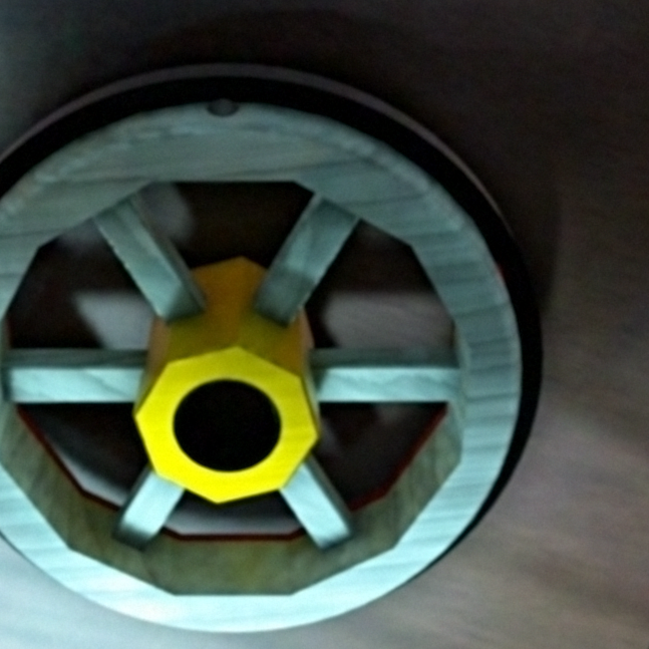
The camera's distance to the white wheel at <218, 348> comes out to 5 inches.
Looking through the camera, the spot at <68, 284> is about 6 inches away.
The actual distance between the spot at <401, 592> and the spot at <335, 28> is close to 3 inches.
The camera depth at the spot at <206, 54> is 5 inches.
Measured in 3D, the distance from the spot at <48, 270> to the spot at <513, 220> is 2 inches.
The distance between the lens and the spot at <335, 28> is 5 inches.
